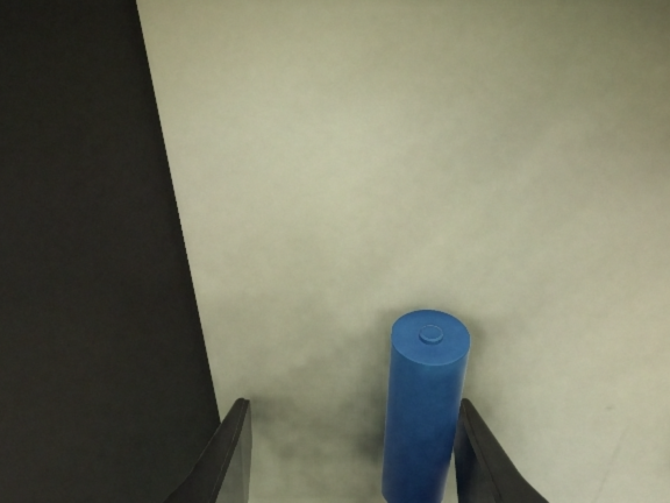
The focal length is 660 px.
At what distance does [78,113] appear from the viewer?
113 mm

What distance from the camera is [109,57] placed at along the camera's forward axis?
107 mm

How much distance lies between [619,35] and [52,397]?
0.469ft

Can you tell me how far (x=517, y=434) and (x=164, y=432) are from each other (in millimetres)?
86

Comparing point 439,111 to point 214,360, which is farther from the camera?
point 214,360

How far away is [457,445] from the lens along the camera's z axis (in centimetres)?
14.1

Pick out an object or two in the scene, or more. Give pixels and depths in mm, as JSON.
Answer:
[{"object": "thin blue rod", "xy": [435, 406], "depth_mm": 124}]

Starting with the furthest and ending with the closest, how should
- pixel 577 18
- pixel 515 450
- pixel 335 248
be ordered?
pixel 515 450
pixel 335 248
pixel 577 18

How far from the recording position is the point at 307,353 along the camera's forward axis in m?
0.138

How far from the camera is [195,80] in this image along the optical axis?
0.333 ft

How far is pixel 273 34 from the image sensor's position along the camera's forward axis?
0.317 feet

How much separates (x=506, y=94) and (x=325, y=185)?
33mm

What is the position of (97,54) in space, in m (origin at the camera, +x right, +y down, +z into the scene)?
(-0.038, -0.032, 0.106)

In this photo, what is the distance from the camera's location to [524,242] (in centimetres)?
11.9

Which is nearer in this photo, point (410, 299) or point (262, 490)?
point (410, 299)

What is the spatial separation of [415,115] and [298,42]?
21 millimetres

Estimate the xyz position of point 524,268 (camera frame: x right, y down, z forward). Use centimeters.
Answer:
(3.5, 0.3, 12.2)

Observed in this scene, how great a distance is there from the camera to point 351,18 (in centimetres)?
9.5
